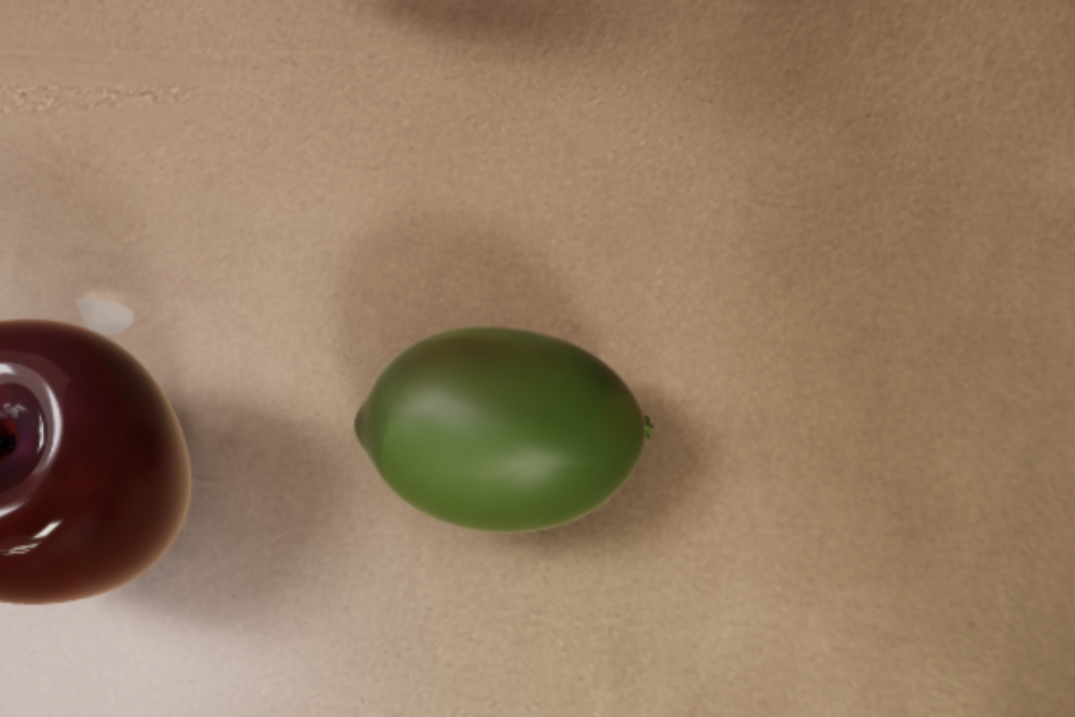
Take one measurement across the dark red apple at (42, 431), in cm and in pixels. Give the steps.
True size: about 7.2 cm
Endpoints: (42, 319), (42, 604)
Size in the image = 604 - 319 = 285 px
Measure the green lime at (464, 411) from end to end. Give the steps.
True size: about 7.2 cm
Endpoints: (382, 370), (617, 488)
Size in the image = sqrt((617 - 382)^2 + (488 - 370)^2) = 263 px
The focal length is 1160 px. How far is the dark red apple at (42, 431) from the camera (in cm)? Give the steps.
Distance from the camera = focal length * true size / size in the image = 1160 * 7.2 / 285 = 29.3 cm
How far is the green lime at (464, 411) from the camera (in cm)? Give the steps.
Distance from the camera = focal length * true size / size in the image = 1160 * 7.2 / 263 = 31.8 cm
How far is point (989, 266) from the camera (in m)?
0.368
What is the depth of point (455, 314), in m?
0.368
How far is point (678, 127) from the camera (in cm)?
38.0
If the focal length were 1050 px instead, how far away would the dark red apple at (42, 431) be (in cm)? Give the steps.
Distance from the camera = focal length * true size / size in the image = 1050 * 7.2 / 285 = 26.5 cm
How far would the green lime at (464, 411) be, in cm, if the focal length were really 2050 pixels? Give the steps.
Distance from the camera = focal length * true size / size in the image = 2050 * 7.2 / 263 = 56.1 cm
